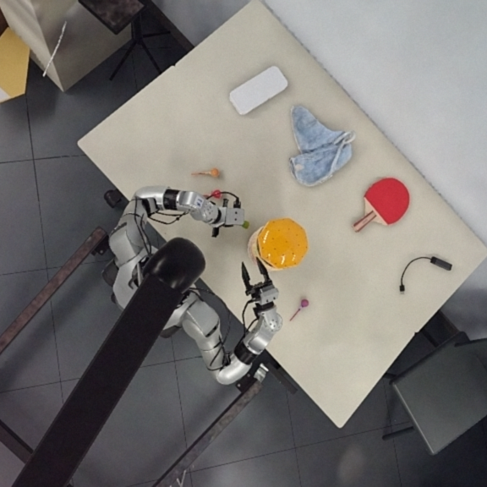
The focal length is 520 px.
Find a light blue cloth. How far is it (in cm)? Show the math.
Position in the image: (330, 150)
Endpoints: (297, 145), (351, 146)
Apparent size = √((351 - 297)² + (146 - 145)²) = 54 px
Real size ≈ 18.3 cm
Distance = focal length × real size / apparent size = 520 × 18.3 / 54 = 176.2 cm
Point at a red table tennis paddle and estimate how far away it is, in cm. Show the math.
Position in the image: (393, 196)
Endpoints: (364, 200), (402, 216)
Apparent size = √((402 - 364)² + (216 - 200)²) = 41 px
Real size ≈ 14.8 cm
Distance = focal length × real size / apparent size = 520 × 14.8 / 41 = 187.7 cm
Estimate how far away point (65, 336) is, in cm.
228.6
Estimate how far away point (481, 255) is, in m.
1.86
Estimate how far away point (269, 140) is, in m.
1.74
